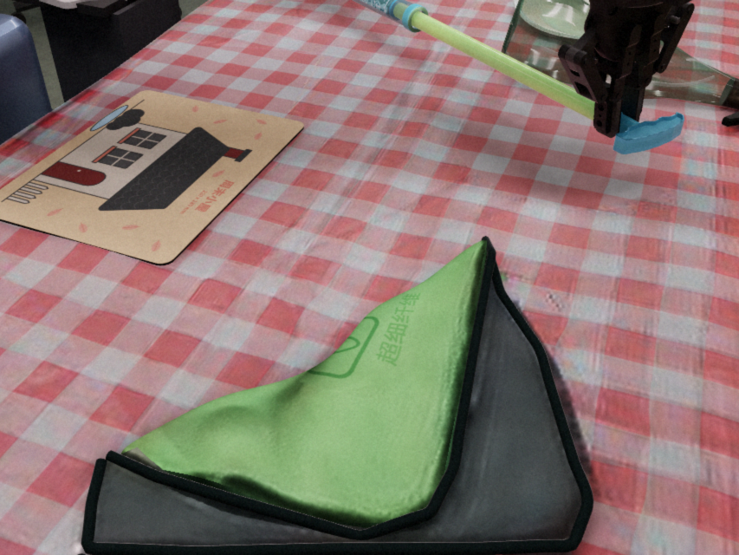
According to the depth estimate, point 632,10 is 24 inches from the camera.
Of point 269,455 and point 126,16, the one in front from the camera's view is point 269,455.
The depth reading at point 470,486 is 18 inches.
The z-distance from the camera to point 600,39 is 24 inches.
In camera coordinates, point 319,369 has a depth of 20 inches.
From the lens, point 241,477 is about 17 inches away.
